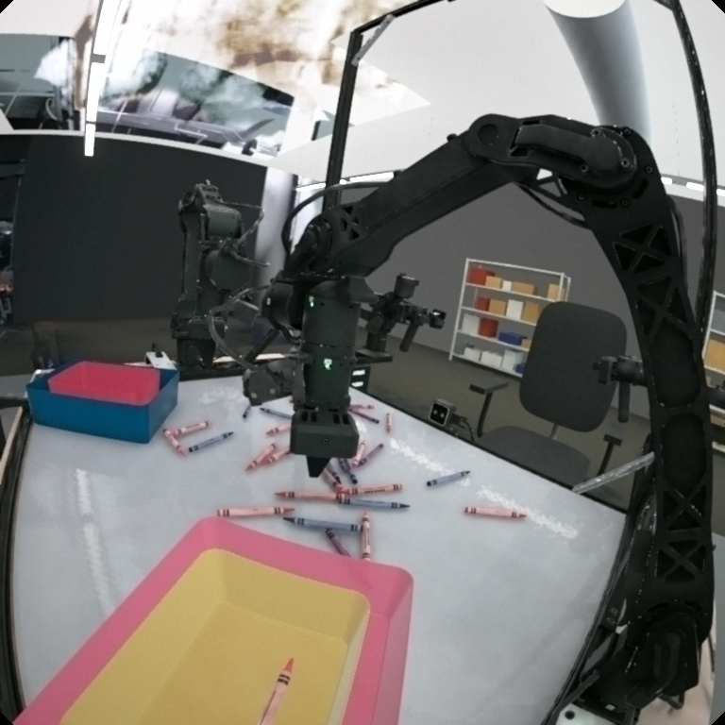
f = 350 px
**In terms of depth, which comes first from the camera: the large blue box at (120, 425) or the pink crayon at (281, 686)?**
The pink crayon

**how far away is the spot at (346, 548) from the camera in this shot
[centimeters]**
33.9 centimetres

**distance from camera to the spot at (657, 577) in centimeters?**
11.5 centimetres

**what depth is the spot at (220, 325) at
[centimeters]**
49.1 centimetres

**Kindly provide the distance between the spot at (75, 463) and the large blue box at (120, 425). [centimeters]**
9.8 centimetres

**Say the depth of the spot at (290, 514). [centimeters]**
38.2 centimetres

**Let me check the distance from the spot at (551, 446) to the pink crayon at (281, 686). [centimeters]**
149.8 centimetres

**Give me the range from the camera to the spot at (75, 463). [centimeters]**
35.3 centimetres

